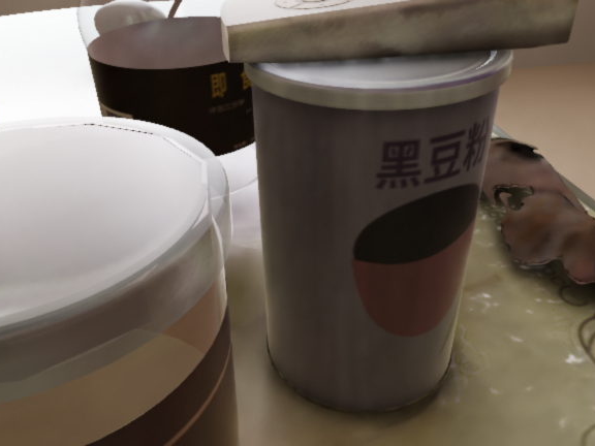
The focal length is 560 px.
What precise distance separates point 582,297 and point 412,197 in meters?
0.196

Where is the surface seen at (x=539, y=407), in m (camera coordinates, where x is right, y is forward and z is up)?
(0.118, 0.279, -0.090)

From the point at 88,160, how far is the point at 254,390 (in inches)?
6.89

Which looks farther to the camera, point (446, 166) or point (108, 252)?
point (446, 166)

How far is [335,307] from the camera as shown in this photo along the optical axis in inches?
9.45

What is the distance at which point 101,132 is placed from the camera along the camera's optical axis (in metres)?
0.168

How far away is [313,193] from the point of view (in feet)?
0.702

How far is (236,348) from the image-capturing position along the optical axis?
1.025 feet

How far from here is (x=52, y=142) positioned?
16.1cm

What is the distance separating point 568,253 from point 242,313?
201 millimetres

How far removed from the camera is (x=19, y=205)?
0.426ft

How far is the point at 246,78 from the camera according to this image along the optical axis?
0.408 m

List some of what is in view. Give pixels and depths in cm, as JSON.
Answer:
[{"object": "crumpled brown cloth", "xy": [577, 232], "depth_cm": 35.3}, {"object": "clear jar", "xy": [10, 278], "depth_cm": 10.6}, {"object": "grey canister", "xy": [395, 242], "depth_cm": 21.9}]

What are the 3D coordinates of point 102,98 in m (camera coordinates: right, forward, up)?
(-0.147, 0.415, 0.094)

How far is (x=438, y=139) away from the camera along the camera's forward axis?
0.198m

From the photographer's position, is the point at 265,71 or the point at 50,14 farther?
the point at 50,14

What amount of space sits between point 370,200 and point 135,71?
0.241 meters

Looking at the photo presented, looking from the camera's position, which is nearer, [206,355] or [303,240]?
[206,355]
